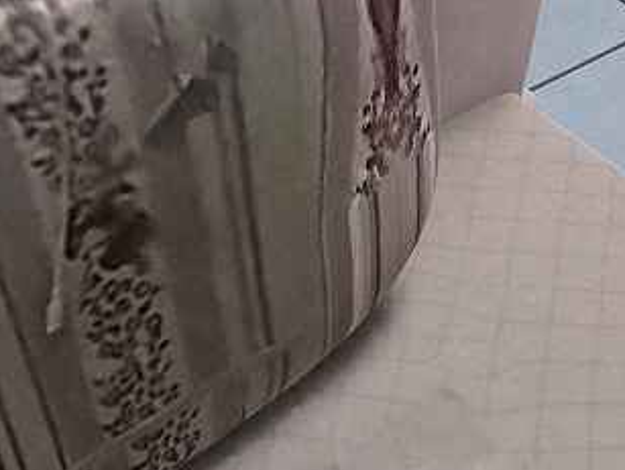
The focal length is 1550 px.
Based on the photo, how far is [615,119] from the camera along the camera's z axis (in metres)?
1.886

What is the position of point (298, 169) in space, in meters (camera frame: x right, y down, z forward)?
(-0.008, -0.038, 0.910)

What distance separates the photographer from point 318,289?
0.968 m

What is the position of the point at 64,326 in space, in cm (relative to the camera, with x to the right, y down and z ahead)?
(-13.1, 4.8, 83.0)

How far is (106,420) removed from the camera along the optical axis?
34.70 inches

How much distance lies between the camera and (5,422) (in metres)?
0.828

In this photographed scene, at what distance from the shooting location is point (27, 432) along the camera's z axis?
0.842m

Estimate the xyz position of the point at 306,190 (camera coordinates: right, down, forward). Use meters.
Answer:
(-0.004, -0.027, 0.922)

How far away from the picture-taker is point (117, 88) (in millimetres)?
795

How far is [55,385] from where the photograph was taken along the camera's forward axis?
2.767 feet

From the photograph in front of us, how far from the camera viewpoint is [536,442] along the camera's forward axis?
3.288 ft

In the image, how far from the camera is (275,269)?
36.66 inches
